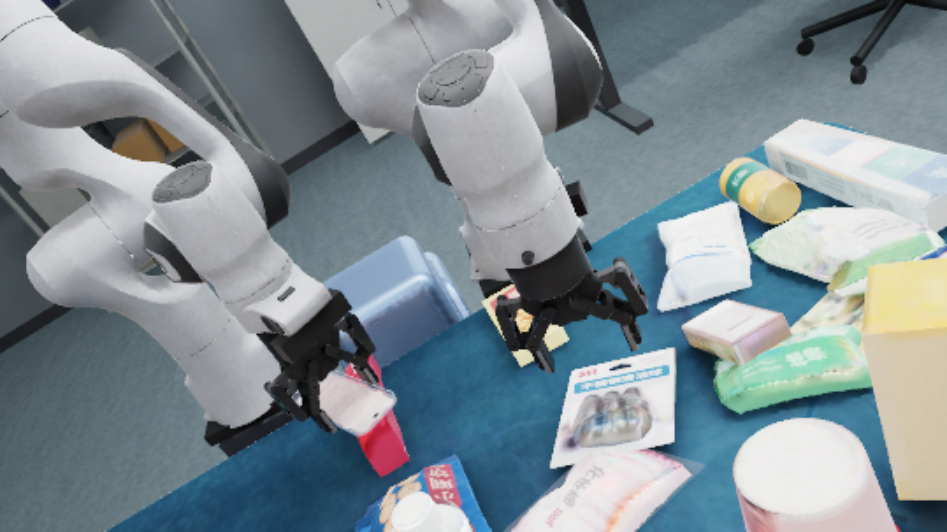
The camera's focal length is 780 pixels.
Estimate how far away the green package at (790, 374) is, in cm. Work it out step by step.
True size ~ 5.9 cm
Edges: (784, 340), (795, 398)
Size in the image = sqrt((795 - 784)**2 + (398 - 340)**2) = 59 px
Distance = focal length * true size / size in the image = 780 * 5.9 / 59 = 78.0 cm
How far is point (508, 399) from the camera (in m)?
0.98
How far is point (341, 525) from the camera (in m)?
0.95
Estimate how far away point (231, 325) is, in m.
1.19
